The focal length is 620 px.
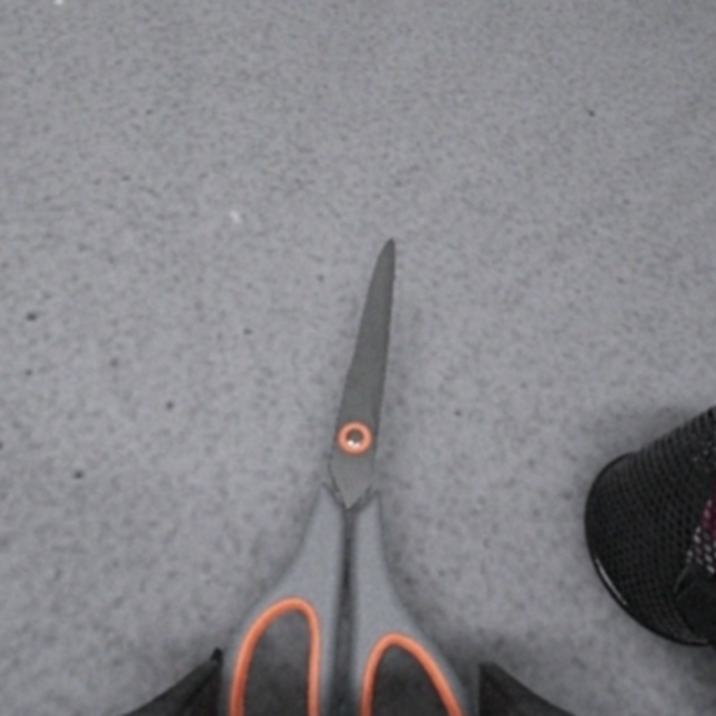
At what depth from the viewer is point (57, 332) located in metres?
0.282

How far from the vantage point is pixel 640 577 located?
9.76 inches

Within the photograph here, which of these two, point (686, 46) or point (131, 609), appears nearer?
point (131, 609)

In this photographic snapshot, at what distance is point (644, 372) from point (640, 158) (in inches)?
6.42

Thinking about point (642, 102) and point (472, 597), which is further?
point (642, 102)

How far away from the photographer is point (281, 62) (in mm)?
389

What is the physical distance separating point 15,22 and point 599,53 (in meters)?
0.399

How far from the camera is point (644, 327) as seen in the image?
0.340 meters

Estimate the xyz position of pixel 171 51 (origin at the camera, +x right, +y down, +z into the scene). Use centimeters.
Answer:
(-11.8, -19.4, 37.7)

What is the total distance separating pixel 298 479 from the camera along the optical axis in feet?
0.889

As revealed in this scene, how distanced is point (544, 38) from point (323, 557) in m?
0.417

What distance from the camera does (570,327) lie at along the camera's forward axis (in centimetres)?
33.2

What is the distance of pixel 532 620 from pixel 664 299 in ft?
0.645

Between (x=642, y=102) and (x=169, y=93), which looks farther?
(x=642, y=102)

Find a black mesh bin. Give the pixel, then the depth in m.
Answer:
(653, 535), 0.234 m

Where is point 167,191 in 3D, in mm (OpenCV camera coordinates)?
(-103, -91, 329)

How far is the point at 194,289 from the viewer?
30.4 cm

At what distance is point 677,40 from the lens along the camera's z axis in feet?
1.554
